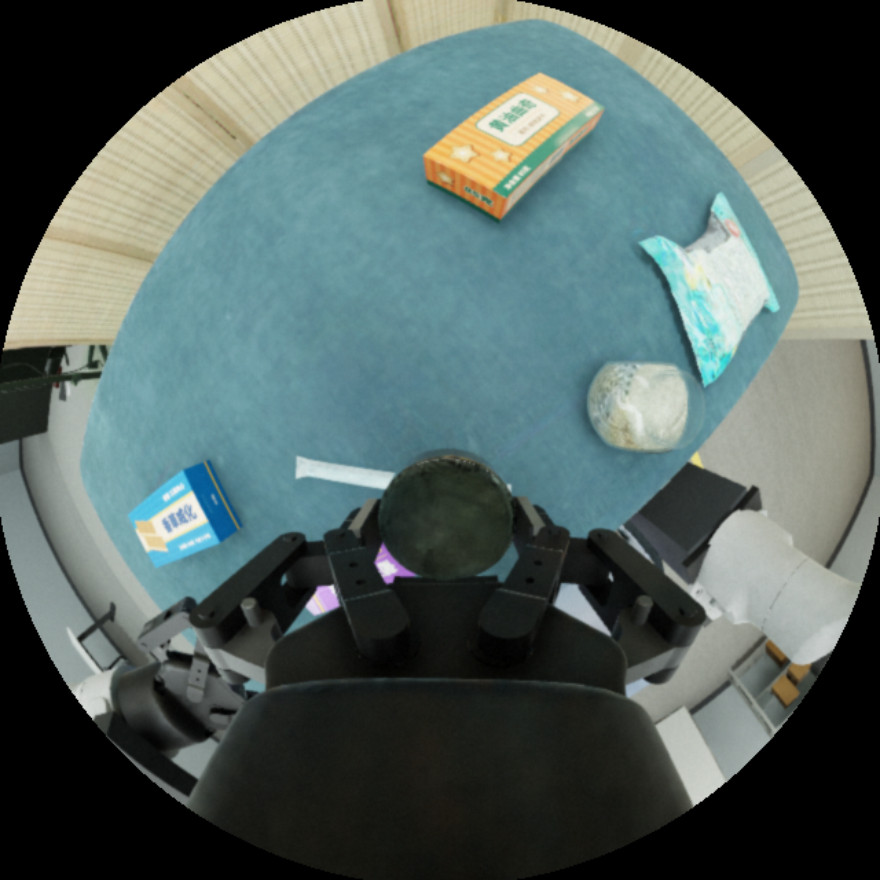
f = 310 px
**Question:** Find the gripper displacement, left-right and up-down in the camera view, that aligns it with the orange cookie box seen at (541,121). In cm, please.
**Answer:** Right 9.5 cm, up 34.6 cm

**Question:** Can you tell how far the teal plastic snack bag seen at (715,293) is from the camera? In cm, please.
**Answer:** ~20.7 cm

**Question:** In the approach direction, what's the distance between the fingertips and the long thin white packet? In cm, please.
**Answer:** ~13.9 cm

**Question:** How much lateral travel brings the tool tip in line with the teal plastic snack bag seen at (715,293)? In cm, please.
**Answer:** Right 28.8 cm

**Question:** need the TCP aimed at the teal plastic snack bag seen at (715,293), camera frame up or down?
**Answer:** Up

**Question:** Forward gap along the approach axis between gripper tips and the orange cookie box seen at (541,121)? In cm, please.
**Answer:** ~9.3 cm

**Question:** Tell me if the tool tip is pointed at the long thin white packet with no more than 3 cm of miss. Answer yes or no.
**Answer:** No

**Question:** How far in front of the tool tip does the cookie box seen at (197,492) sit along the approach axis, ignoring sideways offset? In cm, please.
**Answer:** ~10.8 cm

